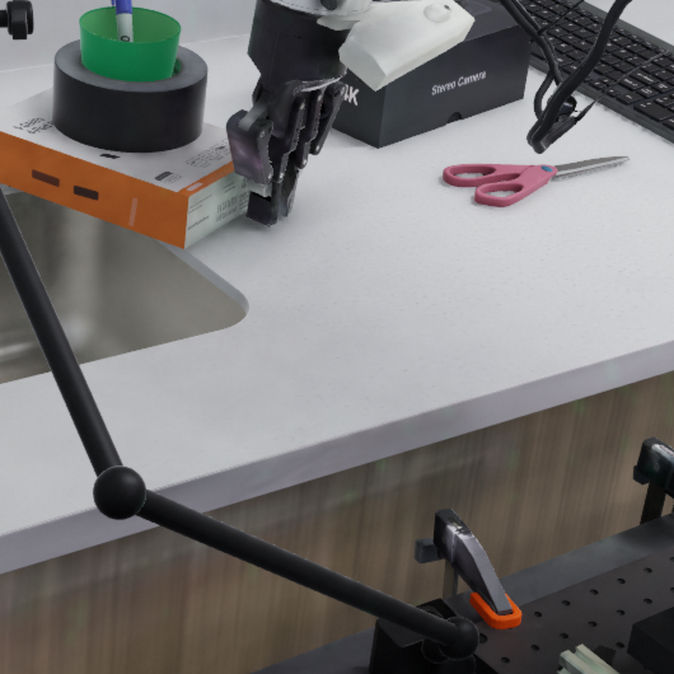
<question>In the actual world, the scissors at pixel (501, 176) are how far from the surface at (204, 141)? Answer in a sentence.</question>
<answer>The distance is about 0.26 metres.</answer>
<question>Estimate how far the surface at (520, 238) lies from the surface at (125, 37) in the physical scene. Tell me briefly.</question>
<answer>~0.34 metres</answer>
<question>i need the depth for the surface at (280, 617)
Tell me briefly.</question>
<answer>Depth: 1.39 metres.</answer>
<question>Along the viewing direction, how far away is the scissors at pixel (501, 176)? Tell me briefly.</question>
<answer>Estimated at 1.68 metres.</answer>
<question>Depth reading at the surface at (577, 391)? Tell me briefly.</question>
<answer>Depth: 1.44 metres.</answer>
<question>Give the depth of the surface at (125, 37) relative to the camera. Answer in a sentence.</question>
<answer>The surface at (125, 37) sits about 1.59 metres away.</answer>
<question>Based on this photo, what's the distance between the surface at (174, 667) and the surface at (346, 494)? Tell me briefly.</question>
<answer>Approximately 0.16 metres.</answer>
